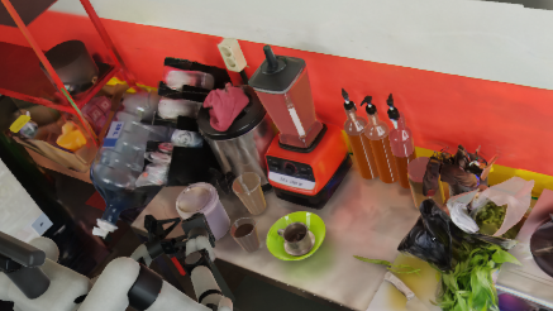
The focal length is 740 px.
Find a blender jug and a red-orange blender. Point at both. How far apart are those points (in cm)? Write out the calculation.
Blender jug: at (298, 108), depth ~ 210.4 cm
Red-orange blender: at (301, 183), depth ~ 223.7 cm
Offset across the image ~ 21.7 cm
Depth offset = 223.7 - 210.4 = 13.3 cm
Distance = sqrt(offset across the image**2 + depth offset**2) = sqrt(21.7**2 + 13.3**2) = 25.5 cm
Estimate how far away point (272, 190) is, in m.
2.378
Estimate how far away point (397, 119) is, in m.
2.047
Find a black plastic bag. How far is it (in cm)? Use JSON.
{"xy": [430, 209], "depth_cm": 193.1}
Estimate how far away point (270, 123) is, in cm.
229.8
